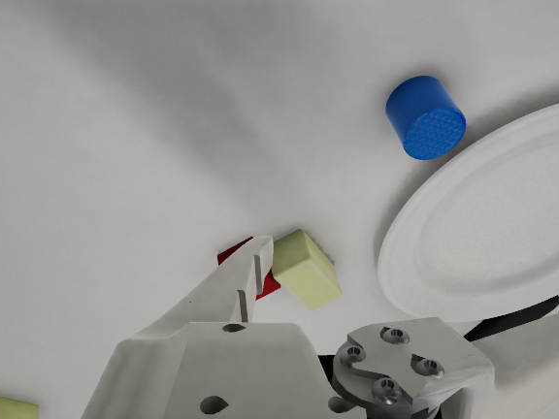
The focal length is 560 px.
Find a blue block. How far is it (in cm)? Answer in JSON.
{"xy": [428, 139], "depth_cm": 21.4}
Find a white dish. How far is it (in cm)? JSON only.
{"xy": [490, 240], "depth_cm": 31.4}
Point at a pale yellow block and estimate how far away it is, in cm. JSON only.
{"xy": [305, 280], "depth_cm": 26.3}
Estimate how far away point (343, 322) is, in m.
0.341
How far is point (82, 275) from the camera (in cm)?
25.1
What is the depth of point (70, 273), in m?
0.248
